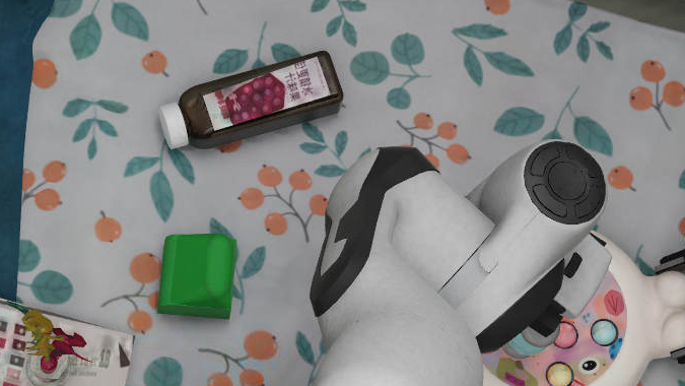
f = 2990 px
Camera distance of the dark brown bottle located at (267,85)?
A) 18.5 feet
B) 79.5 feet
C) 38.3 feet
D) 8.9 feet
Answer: D) 8.9 feet
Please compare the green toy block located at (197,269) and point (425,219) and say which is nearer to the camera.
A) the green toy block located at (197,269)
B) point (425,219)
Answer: B) point (425,219)
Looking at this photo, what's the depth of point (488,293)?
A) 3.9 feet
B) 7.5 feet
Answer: B) 7.5 feet
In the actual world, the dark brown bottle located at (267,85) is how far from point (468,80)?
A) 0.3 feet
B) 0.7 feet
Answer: B) 0.7 feet
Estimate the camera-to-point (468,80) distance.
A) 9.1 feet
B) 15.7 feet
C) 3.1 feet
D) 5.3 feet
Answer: A) 9.1 feet
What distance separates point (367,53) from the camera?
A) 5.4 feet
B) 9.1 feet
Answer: B) 9.1 feet
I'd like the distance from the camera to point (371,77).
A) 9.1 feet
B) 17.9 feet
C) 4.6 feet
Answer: A) 9.1 feet
